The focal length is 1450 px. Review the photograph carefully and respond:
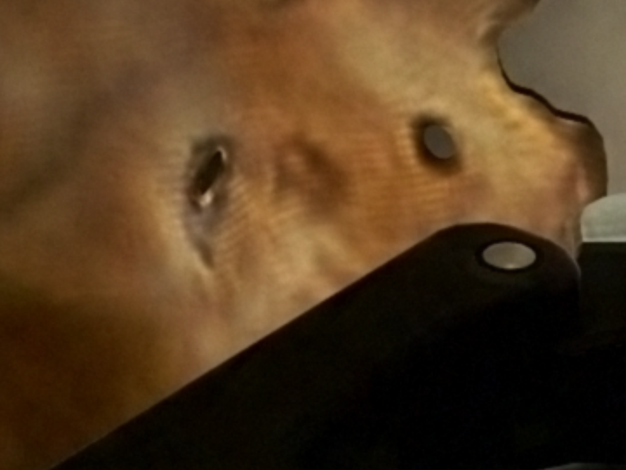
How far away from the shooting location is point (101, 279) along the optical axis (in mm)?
268

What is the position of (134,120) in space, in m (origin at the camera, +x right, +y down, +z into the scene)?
(-0.030, -0.019, 0.252)

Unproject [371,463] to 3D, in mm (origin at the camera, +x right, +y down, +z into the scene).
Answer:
(4, 16, 105)

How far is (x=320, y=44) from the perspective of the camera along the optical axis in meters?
0.230

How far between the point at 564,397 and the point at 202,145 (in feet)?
0.453

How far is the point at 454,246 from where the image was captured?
4.72 inches

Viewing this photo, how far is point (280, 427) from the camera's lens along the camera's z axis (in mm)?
99

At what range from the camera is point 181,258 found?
260 mm

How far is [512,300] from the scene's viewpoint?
112 mm

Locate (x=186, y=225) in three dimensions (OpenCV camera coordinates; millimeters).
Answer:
(-21, -2, 256)

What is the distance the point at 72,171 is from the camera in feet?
0.852

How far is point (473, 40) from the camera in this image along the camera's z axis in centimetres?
20.9

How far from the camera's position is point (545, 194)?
0.217 m
